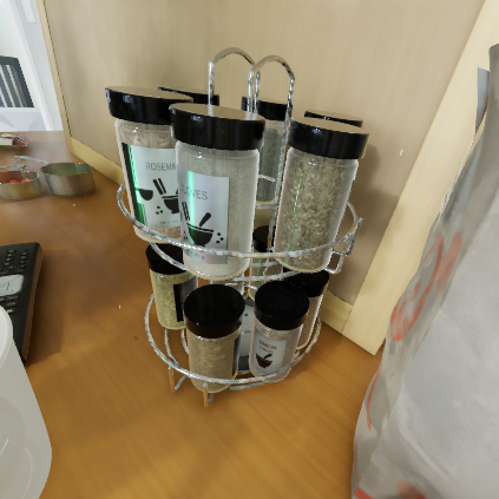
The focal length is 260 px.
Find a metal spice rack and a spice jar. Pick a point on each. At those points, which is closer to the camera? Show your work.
Metal spice rack: at (244, 347), depth: about 28.1 cm
Spice jar: at (210, 353), depth: about 19.7 cm
Depths: 19.7 < 28.1
Closer: spice jar
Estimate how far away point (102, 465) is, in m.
0.19
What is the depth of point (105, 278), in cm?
34.7
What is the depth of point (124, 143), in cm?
14.7
